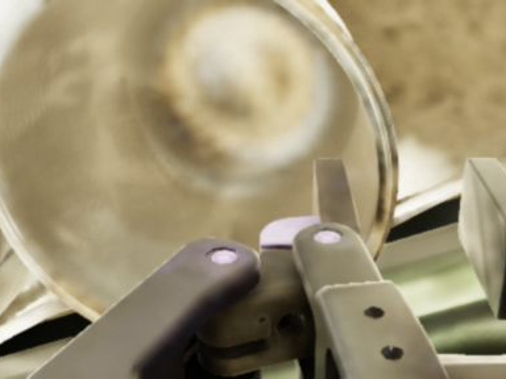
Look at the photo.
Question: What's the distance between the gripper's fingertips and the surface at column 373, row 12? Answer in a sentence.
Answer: The surface at column 373, row 12 is located 81 mm from the end effector's fingertips.

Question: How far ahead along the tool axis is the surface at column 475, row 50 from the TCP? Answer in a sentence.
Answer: For the fingertips to be even with the surface at column 475, row 50, the arm must advance 70 mm.

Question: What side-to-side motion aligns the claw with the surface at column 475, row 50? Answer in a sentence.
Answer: Centering the tool tip on the surface at column 475, row 50 calls for a sideways translation of 34 mm to the right.

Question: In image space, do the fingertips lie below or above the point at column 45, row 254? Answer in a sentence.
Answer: In the frame, the fingertips are above the point at column 45, row 254.

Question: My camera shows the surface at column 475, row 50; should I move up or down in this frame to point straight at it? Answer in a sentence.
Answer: Judging by the wrist camera, the tool tip reaches alignment with the surface at column 475, row 50 by moving up.

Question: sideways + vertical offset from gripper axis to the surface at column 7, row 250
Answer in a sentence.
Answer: Centering the claw on the surface at column 7, row 250 means moving it 110 mm to the left and 32 mm down.

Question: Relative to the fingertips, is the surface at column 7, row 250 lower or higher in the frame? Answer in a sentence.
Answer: In the frame, the surface at column 7, row 250 appears lower than the fingertips.

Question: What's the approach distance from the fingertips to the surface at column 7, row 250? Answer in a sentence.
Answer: The axial distance from the jaws to the surface at column 7, row 250 is 33 mm.

